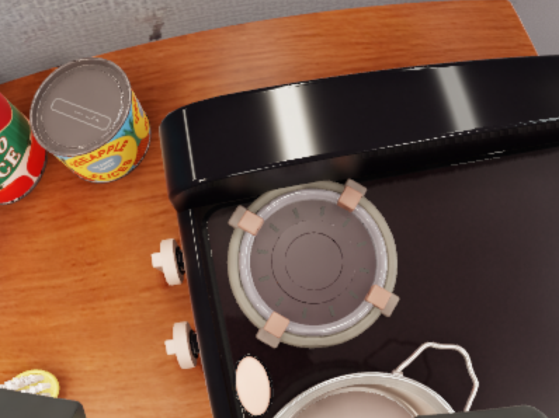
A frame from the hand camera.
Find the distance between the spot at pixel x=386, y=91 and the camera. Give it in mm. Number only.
220

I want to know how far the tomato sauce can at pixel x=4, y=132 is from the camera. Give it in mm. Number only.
243

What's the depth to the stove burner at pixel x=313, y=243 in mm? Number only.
236

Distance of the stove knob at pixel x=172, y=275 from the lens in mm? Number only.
249

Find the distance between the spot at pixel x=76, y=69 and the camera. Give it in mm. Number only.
267

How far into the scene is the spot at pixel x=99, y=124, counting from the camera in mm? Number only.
256

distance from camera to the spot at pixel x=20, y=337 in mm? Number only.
271

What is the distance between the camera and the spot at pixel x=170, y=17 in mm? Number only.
308

